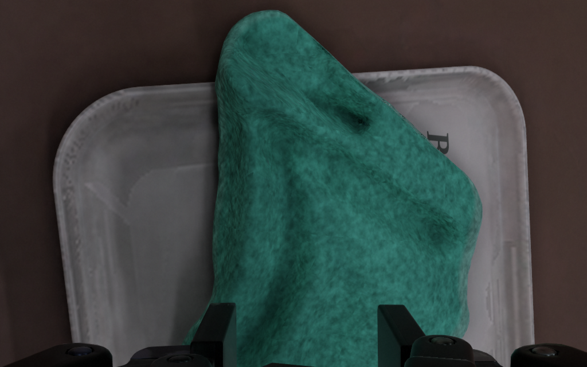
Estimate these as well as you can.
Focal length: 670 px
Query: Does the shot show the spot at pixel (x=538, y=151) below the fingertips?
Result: no
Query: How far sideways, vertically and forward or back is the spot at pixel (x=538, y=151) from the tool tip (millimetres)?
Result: right by 124 mm, up by 48 mm, forward by 176 mm
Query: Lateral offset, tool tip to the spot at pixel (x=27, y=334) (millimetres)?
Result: left by 103 mm
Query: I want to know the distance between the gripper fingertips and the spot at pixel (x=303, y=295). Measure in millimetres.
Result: 89 mm
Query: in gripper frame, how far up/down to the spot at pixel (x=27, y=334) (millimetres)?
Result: down by 18 mm
